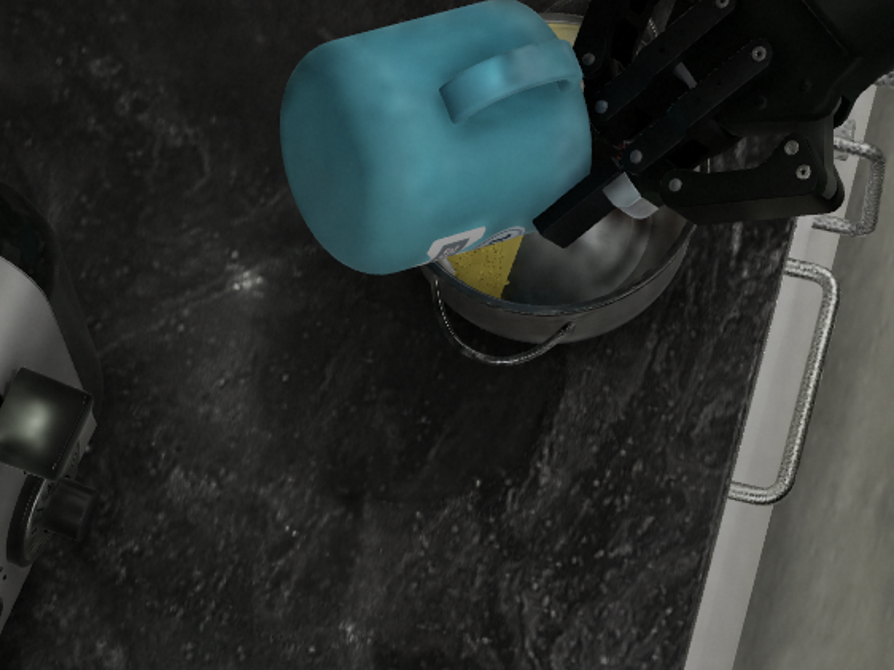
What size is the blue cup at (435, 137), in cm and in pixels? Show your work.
Physical size ≈ 11.1 cm
Opposite edges: (286, 176), (585, 99)
Size in pixels = √((585 - 286)² + (176 - 99)²) = 309 px
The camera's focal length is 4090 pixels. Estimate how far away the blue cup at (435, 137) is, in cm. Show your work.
Depth = focal length · physical size / size in pixels = 4090 · 11.1 / 309 = 146.9 cm
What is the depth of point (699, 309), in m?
1.560
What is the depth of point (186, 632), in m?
1.517
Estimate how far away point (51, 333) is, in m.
1.425
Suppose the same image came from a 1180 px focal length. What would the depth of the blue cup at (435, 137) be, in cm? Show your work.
Depth = focal length · physical size / size in pixels = 1180 · 11.1 / 309 = 42.4 cm
